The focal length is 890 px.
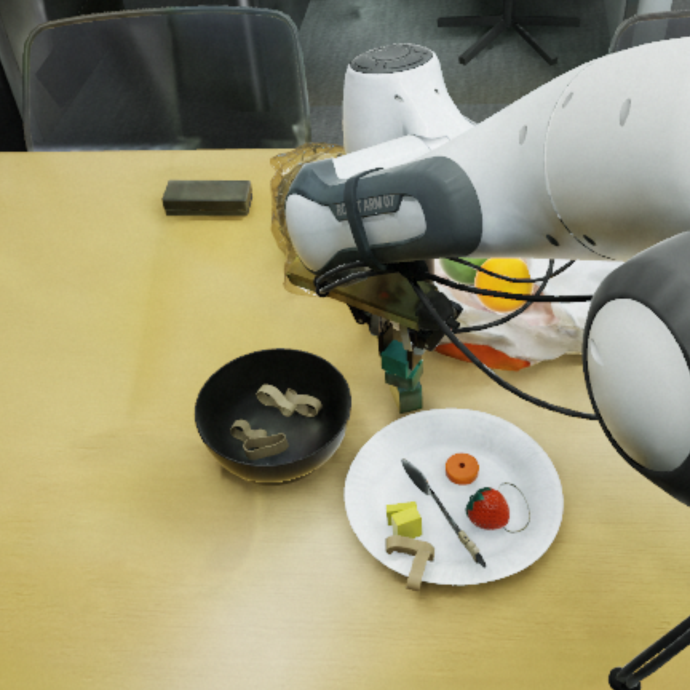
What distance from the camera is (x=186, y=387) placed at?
3.540ft

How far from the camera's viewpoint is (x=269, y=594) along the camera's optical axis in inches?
34.29

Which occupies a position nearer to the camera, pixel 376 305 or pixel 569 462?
pixel 376 305

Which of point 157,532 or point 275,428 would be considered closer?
point 157,532

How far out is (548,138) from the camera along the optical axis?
17.70 inches

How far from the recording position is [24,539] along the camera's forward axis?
0.938 metres

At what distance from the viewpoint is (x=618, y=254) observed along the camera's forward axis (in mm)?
453

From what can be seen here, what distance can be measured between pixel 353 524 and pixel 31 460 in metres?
0.385

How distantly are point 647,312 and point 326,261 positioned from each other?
0.369 meters

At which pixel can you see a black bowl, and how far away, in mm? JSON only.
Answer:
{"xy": [229, 395], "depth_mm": 1020}

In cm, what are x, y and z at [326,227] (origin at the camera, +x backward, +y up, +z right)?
(-64.1, 8.4, -1.3)

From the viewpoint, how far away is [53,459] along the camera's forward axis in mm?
1013

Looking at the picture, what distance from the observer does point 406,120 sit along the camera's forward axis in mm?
700

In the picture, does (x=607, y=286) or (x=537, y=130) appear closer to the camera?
(x=607, y=286)

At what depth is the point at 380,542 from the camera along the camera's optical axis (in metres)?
0.887

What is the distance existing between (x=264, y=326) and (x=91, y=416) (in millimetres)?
241

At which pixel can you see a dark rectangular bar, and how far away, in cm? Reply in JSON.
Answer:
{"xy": [186, 192], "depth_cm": 132.1}

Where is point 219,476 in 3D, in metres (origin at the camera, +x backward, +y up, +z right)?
(-0.979, -0.145, -0.138)

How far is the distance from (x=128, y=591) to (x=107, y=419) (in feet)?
0.780
